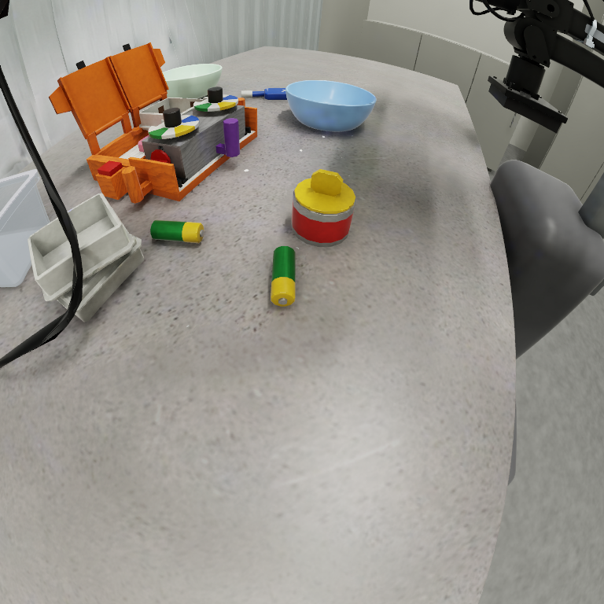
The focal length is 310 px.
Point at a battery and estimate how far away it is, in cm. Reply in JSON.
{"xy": [281, 265], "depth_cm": 21.5}
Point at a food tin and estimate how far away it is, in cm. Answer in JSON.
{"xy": [339, 223], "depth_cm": 23.4}
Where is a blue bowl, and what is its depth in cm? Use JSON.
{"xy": [347, 101], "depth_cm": 41.9}
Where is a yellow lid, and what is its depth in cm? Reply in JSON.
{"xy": [322, 185], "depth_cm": 22.9}
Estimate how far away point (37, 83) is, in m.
0.29
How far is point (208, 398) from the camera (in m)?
0.17
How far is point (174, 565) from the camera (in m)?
0.12
